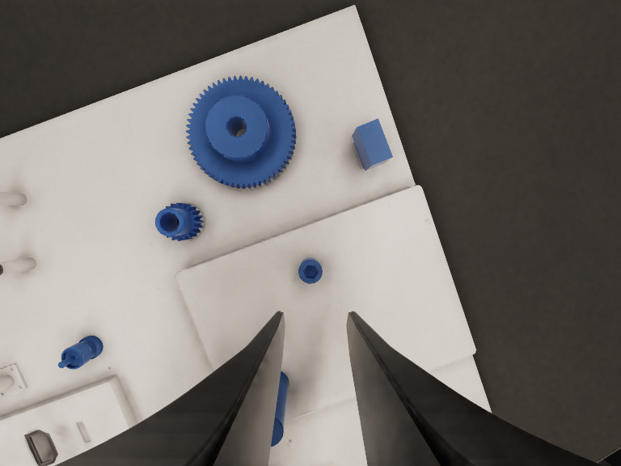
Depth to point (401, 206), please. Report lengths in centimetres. 15.7 centimetres.
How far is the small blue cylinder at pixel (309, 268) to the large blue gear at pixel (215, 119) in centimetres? 9.4 centimetres.
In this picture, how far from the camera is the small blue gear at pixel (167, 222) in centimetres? 15.8 centimetres.
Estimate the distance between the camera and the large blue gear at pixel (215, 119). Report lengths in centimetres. 14.7 centimetres.
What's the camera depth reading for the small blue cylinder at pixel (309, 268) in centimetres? 14.8 centimetres.
